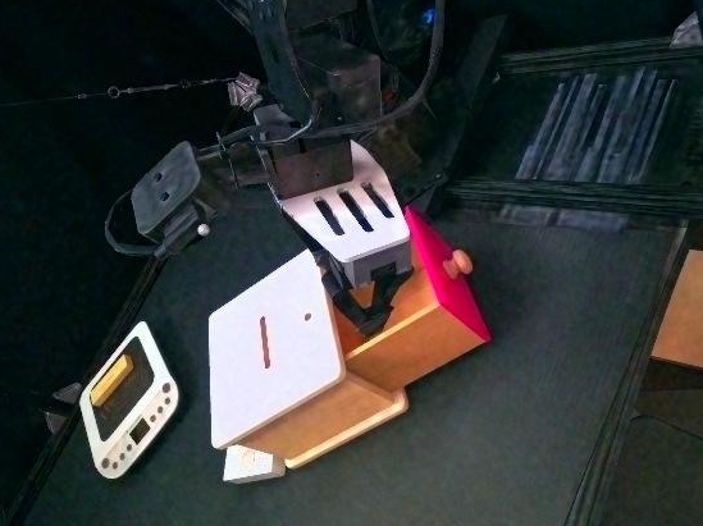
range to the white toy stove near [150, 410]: 75 centimetres.
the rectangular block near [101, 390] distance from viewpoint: 81 centimetres.
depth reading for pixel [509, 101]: 65 centimetres.
